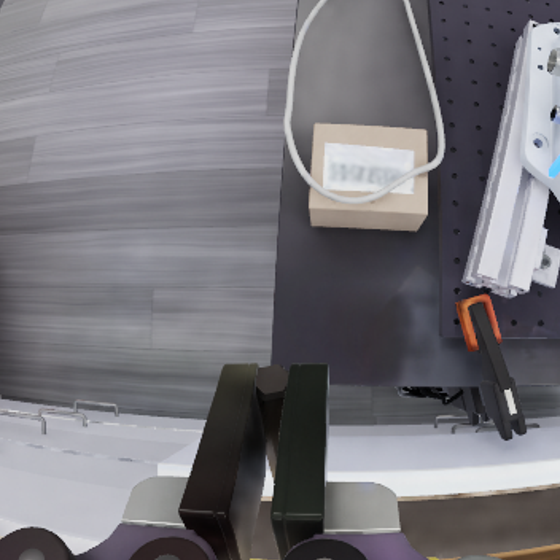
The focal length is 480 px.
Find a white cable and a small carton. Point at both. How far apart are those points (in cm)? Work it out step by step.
White cable: pixel (288, 139), depth ~ 36.0 cm
Small carton: pixel (334, 171), depth ~ 36.0 cm
Difference in the image plane ~ 4.5 cm
Depth difference = 36.0 - 36.0 = 0.0 cm
Distance = sqrt(difference in the image plane**2 + depth difference**2) = sqrt(4.5**2 + 0.0**2) = 4.5 cm
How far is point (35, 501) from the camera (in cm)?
33.4
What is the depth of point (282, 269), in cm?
40.1
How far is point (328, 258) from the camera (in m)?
0.40
